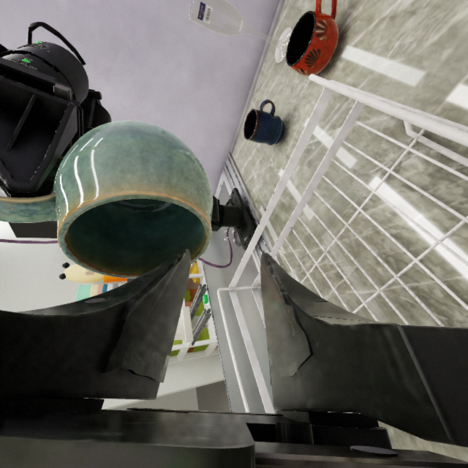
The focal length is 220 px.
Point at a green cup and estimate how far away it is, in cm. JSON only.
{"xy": [126, 213], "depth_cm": 21.0}
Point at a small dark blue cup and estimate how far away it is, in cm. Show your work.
Pixel: (263, 132)
Edge pixels: (246, 117), (285, 125)
Span in pixels = sqrt((285 - 246)**2 + (125 - 117)**2) = 40 px
Physical span ~ 9.0 cm
Depth = focal length * physical span / span in pixels = 220 * 9.0 / 40 = 49.5 cm
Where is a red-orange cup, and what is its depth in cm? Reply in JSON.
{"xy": [308, 37], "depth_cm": 40.2}
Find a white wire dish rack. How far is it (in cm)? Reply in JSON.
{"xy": [404, 111], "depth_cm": 14.1}
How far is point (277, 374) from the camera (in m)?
0.10
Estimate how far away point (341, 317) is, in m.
0.06
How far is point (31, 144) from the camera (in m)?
0.14
